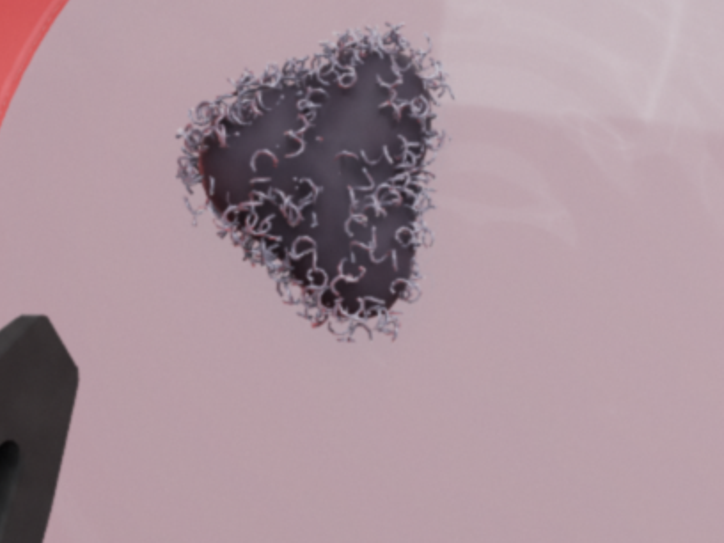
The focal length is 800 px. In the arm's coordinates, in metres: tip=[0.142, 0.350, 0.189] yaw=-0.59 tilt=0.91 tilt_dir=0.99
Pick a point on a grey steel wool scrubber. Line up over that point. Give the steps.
Grey steel wool scrubber: pixel (334, 188)
Going straight down, the gripper lands at: (461, 331)
Offset right in the image ≈ -0.030 m
Offset up in the image ≈ 0.034 m
Image right, in the arm's axes = (cos(yaw), sin(yaw)) = (cos(-0.59), sin(-0.59)) = (0.831, -0.556)
Image up, in the arm's axes = (-sin(yaw), cos(yaw)) = (0.556, 0.831)
Move = offset right × image right + offset up × image up = -0.030 × (0.831, -0.556) + 0.034 × (0.556, 0.831) = (-0.006, 0.045) m
Target = tip + move = (0.142, 0.350) + (-0.006, 0.045) = (0.136, 0.395) m
Distance to move = √((-0.006)² + 0.045²) = 0.045 m
Already lined up (within 0.02 m)? 0.045 ≥ 0.02, so no
